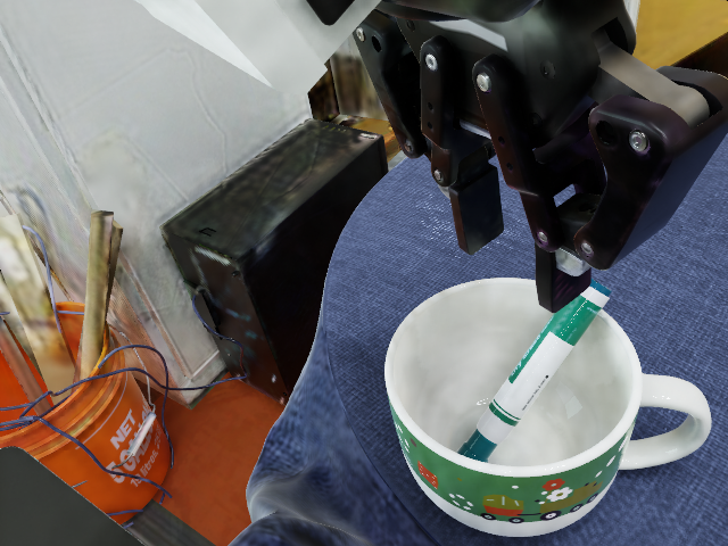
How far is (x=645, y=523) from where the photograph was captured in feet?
0.98

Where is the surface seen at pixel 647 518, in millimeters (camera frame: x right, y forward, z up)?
(147, 301, -127)

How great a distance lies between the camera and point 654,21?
1.59 metres

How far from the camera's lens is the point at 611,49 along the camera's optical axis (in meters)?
0.15

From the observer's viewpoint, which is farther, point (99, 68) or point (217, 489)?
point (217, 489)

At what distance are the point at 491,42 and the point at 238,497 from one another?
3.764ft

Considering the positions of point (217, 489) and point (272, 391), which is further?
point (272, 391)

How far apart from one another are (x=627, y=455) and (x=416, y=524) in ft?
0.39

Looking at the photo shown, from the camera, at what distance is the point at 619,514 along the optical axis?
0.30 m

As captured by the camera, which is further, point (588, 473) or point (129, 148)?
point (129, 148)

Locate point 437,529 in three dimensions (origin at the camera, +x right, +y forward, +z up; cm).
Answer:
(4.0, 31.3, -13.8)

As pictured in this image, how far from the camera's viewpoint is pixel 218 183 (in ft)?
3.82

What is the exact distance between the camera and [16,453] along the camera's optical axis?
33.7 cm

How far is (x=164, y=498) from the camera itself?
117.3 cm

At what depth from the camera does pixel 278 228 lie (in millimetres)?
1034

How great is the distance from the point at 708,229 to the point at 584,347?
21.9 centimetres

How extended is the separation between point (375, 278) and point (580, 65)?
0.34m
